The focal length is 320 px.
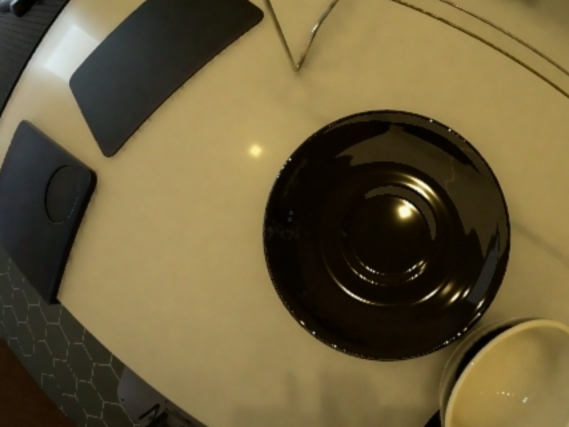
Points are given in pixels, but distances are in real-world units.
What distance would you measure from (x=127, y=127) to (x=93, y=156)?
4.9cm

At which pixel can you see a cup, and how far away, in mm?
(515,398), 167 mm

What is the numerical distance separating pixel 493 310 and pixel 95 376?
5.527 feet

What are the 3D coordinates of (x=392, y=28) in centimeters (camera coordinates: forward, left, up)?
(23.7, -8.7, 16.1)

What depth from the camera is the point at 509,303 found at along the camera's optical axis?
0.629 feet

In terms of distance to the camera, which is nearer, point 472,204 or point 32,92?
point 472,204

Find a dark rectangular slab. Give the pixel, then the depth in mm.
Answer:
[44, 171], 284 mm

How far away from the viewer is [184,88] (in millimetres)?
268

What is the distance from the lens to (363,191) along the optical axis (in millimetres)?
203

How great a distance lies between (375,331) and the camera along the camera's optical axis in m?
0.187

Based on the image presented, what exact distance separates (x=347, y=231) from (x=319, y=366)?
0.102 metres

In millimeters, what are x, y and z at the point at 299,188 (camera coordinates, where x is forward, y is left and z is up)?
(204, -9, 16)

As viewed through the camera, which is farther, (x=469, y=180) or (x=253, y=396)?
(x=253, y=396)

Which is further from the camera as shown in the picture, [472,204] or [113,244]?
[113,244]

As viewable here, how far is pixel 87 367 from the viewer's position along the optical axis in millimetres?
1273

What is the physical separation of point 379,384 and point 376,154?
0.164 meters

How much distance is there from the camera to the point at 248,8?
26.3cm

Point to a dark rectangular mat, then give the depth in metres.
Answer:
[188, 15], 0.277 metres

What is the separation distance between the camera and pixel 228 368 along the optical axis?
0.230m

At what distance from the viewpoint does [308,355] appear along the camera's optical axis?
0.219 m
